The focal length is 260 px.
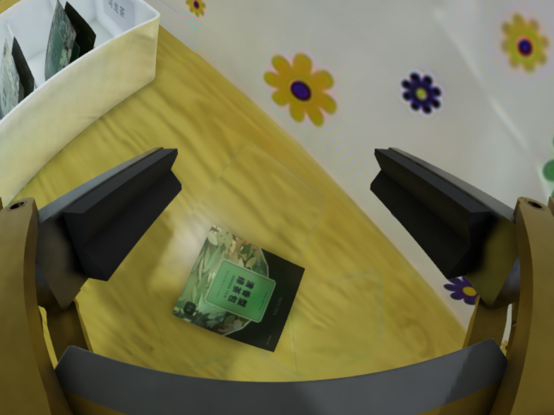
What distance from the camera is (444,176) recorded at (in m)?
0.070

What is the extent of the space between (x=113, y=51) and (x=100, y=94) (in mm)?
42

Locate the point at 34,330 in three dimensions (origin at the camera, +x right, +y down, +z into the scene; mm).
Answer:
(-24, 13, 15)

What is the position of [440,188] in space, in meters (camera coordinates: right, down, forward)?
(0.046, -0.005, 0.062)

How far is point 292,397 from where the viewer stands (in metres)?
0.017

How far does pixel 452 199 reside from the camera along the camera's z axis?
56 millimetres

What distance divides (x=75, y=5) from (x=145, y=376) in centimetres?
35.4

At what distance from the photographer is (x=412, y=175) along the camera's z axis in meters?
0.077

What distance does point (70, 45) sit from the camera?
0.122m

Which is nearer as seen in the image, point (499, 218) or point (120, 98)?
point (499, 218)

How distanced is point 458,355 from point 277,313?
7.75 inches

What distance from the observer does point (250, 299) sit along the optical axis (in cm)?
19.3

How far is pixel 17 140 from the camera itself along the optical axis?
4.32 inches

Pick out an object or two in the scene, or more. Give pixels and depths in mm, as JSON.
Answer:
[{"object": "white tea bag", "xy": [12, 83], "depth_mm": 104}, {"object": "green tea bag", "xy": [236, 282], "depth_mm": 192}]

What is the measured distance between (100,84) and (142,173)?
14.8 centimetres

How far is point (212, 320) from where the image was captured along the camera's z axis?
0.593 feet

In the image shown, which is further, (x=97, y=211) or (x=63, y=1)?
(x=63, y=1)

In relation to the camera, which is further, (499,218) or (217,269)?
(217,269)
